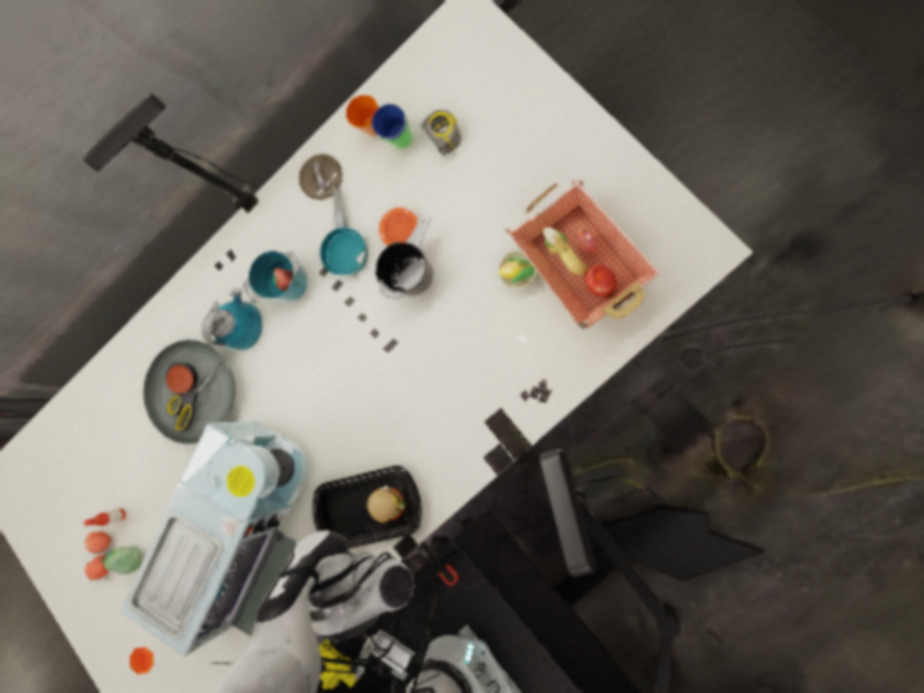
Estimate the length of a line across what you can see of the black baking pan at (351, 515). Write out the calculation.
Physical size: about 25.8 cm
Opposite edges: (314, 522), (420, 495)
Size in pixels = sqrt((420 - 314)^2 + (522 - 495)^2) = 109 px
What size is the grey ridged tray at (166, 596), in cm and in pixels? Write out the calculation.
Physical size: about 23.1 cm
Opposite edges: (152, 624), (198, 525)
Size in pixels = sqrt((198 - 152)^2 + (624 - 525)^2) = 109 px
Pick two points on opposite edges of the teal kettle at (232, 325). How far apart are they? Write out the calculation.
Physical size: about 13.9 cm
Opposite edges: (211, 344), (255, 305)
Size in pixels = sqrt((255 - 211)^2 + (344 - 305)^2) = 59 px
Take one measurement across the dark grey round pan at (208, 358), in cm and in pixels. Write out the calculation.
Physical size: about 24.5 cm
Opposite edges: (149, 419), (227, 361)
Size in pixels = sqrt((227 - 149)^2 + (419 - 361)^2) = 97 px
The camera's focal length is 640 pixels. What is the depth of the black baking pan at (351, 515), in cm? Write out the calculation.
Depth = focal length * physical size / size in pixels = 640 * 25.8 / 109 = 151.5 cm
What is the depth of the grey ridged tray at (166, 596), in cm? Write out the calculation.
Depth = focal length * physical size / size in pixels = 640 * 23.1 / 109 = 135.6 cm
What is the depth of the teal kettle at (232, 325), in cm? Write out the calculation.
Depth = focal length * physical size / size in pixels = 640 * 13.9 / 59 = 150.8 cm
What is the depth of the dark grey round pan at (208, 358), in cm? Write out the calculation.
Depth = focal length * physical size / size in pixels = 640 * 24.5 / 97 = 161.6 cm
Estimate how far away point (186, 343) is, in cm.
157.9
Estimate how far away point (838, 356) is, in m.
1.953
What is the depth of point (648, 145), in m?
2.133
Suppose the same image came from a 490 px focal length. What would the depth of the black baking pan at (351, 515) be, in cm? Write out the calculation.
Depth = focal length * physical size / size in pixels = 490 * 25.8 / 109 = 116.0 cm
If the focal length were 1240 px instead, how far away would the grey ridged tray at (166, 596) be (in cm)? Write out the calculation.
Depth = focal length * physical size / size in pixels = 1240 * 23.1 / 109 = 262.8 cm
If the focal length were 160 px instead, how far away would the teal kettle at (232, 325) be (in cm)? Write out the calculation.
Depth = focal length * physical size / size in pixels = 160 * 13.9 / 59 = 37.7 cm
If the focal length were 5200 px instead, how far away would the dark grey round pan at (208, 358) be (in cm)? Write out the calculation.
Depth = focal length * physical size / size in pixels = 5200 * 24.5 / 97 = 1313.4 cm
